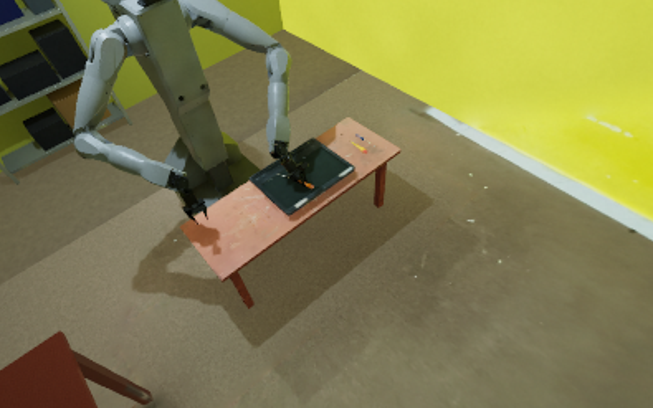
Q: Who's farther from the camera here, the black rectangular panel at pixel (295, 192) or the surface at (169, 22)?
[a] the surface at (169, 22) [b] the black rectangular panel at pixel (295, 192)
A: [b] the black rectangular panel at pixel (295, 192)
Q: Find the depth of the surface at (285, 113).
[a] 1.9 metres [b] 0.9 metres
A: [a] 1.9 metres
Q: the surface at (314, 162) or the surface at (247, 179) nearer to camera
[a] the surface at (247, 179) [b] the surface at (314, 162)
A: [b] the surface at (314, 162)
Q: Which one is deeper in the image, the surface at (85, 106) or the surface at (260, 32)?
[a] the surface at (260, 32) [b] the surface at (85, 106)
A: [a] the surface at (260, 32)
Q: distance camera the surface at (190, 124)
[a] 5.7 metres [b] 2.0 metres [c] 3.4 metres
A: [b] 2.0 metres
